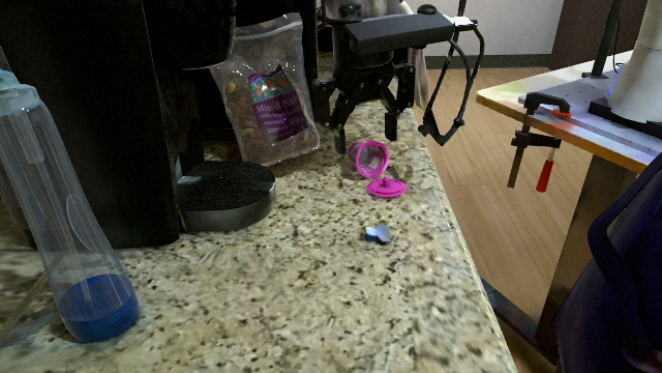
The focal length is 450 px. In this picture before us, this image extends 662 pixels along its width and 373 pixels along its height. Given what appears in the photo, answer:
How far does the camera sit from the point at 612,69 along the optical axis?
49.65 inches

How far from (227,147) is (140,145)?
0.919 ft

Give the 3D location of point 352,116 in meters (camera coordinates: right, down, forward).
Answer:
(0.038, -0.126, 0.815)

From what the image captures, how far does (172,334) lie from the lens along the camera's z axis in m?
0.411

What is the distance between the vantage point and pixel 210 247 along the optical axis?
0.514 meters

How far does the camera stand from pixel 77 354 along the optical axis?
395 millimetres

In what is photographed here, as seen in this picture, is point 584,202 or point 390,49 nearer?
point 390,49

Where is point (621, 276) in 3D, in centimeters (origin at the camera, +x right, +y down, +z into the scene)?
(28.3, 8.7, 44.2)

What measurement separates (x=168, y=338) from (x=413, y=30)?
0.385 meters

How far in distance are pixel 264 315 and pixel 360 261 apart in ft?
0.393

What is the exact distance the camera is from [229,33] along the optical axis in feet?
1.497

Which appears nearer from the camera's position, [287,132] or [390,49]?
[390,49]

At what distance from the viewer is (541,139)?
1.051 m

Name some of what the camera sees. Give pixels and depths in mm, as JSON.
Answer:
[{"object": "snack mix bag", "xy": [267, 75], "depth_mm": 635}, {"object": "clear bottle", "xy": [71, 260], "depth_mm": 360}, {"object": "pink container", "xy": [374, 161], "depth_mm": 650}]

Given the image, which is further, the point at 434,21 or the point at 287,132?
the point at 287,132

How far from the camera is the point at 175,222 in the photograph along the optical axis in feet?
1.676

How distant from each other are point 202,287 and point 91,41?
0.248m

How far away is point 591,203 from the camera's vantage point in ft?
3.493
